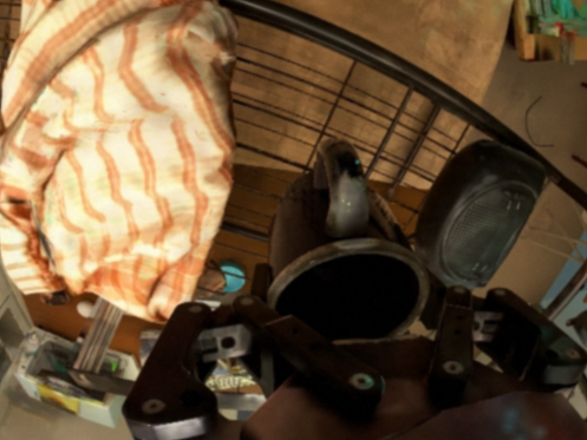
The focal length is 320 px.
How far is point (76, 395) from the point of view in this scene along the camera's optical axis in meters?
0.693

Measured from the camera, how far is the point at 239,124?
1.704 ft

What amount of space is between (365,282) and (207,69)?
0.153 metres

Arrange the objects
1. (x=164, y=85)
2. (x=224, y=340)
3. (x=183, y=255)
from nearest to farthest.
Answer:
1. (x=224, y=340)
2. (x=164, y=85)
3. (x=183, y=255)

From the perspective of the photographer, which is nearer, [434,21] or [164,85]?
[164,85]

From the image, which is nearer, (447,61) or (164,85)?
(164,85)

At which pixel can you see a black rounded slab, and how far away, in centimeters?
[480, 184], 20.5 centimeters

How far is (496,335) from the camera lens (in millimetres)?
115

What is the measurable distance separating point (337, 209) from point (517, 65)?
1662 mm

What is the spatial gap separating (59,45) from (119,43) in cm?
6.4

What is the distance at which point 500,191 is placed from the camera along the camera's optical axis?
20.5cm

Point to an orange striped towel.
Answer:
(66, 209)

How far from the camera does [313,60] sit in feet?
1.538

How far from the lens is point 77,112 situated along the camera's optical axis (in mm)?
155

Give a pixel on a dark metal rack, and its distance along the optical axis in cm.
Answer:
(423, 80), 19.7 cm

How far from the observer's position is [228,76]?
168 mm

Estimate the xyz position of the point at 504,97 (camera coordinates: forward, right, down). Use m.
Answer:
(1.243, 1.031, -0.582)

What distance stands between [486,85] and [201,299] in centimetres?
74.9

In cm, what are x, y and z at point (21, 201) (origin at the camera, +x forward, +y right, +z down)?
(19.9, -22.5, -1.5)

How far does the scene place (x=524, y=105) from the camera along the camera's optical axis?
1.261 meters
